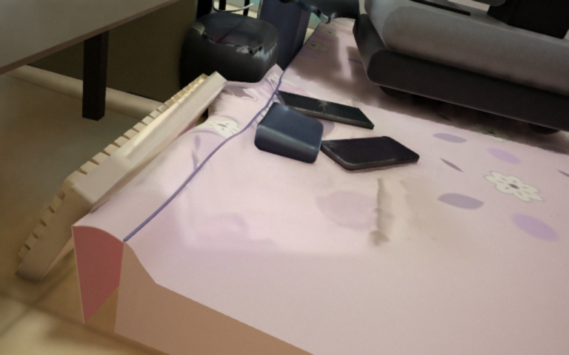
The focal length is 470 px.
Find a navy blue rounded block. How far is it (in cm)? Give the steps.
Position in the image: (294, 128)
Opposite edges: (258, 123), (321, 141)
Apparent size = sqrt((321 - 258)^2 + (141 - 123)^2) = 66 px
True size ≈ 9.2 cm
Distance = focal length * true size / apparent size = 470 * 9.2 / 66 = 65.5 cm
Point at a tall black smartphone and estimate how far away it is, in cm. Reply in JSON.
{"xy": [356, 115], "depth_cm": 82.0}
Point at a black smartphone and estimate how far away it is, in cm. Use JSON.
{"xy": [350, 158], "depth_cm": 64.7}
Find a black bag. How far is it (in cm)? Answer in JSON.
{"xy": [244, 51], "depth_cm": 75.5}
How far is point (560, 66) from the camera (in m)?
0.877
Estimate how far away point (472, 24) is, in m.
0.875
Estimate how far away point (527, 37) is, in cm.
88.2
